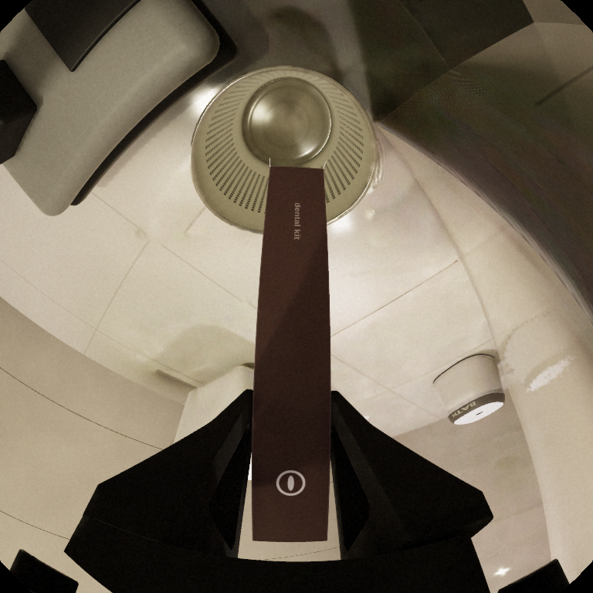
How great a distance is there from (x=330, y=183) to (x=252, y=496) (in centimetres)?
39.8

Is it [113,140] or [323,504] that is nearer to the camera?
[323,504]

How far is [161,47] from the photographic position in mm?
213

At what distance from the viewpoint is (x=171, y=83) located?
0.27 meters

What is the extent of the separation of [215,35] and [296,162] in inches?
12.86

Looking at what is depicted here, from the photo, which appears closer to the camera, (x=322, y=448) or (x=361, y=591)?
(x=361, y=591)

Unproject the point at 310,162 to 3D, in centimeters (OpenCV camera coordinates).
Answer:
(3.0, -27.8, 52.1)

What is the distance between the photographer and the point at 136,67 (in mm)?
226

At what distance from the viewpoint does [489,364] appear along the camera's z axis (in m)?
1.08

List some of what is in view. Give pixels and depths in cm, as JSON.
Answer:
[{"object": "long dark brown box", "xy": [287, 425], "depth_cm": 9.5}]

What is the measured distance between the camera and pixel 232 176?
0.39m

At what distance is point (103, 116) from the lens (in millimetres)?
265

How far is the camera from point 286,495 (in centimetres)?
8.5

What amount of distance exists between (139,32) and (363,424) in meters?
0.45

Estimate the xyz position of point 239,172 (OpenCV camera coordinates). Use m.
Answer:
(-0.095, -0.206, 0.418)

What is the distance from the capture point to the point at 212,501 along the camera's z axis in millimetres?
73

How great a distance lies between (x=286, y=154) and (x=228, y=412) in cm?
55.0
